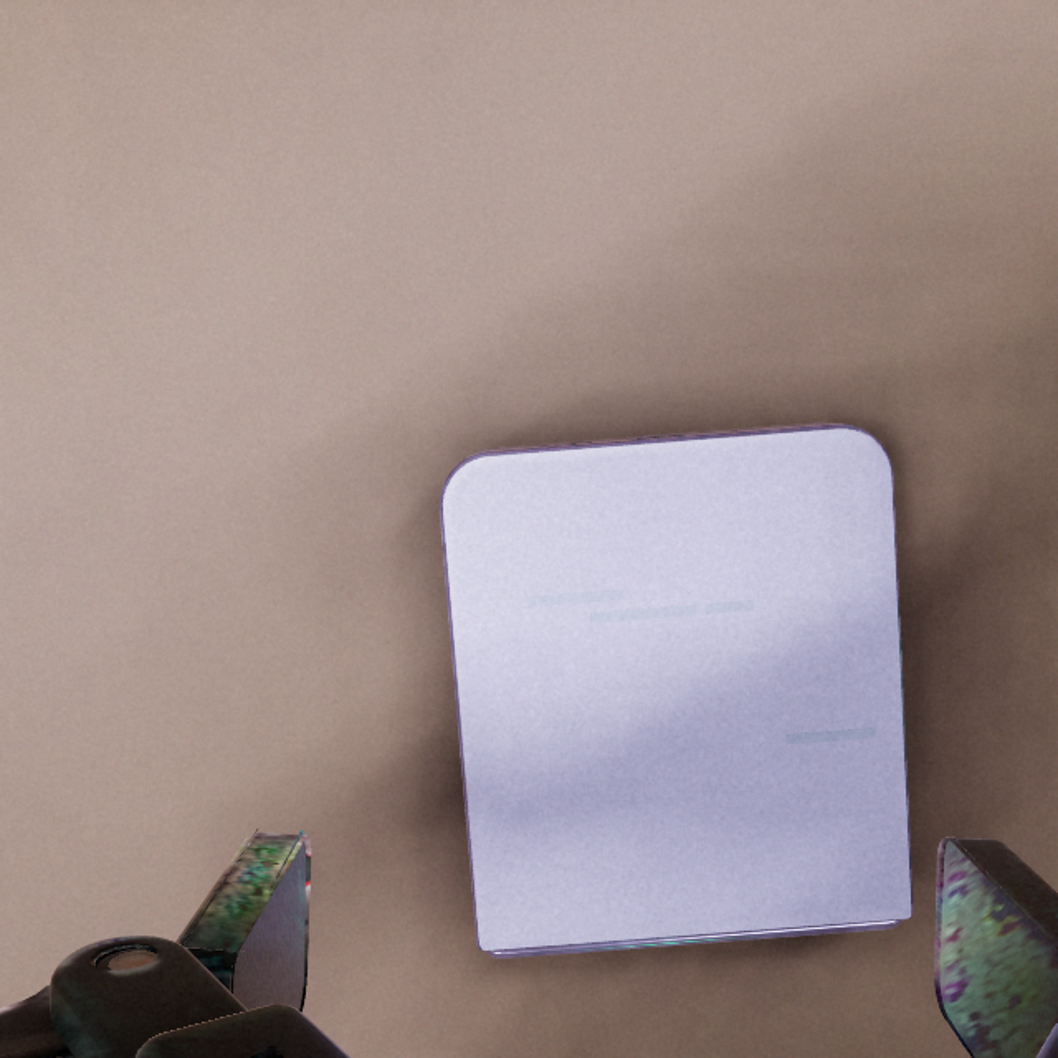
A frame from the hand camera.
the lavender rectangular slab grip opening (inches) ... 2.9
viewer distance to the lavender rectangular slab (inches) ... 8.1
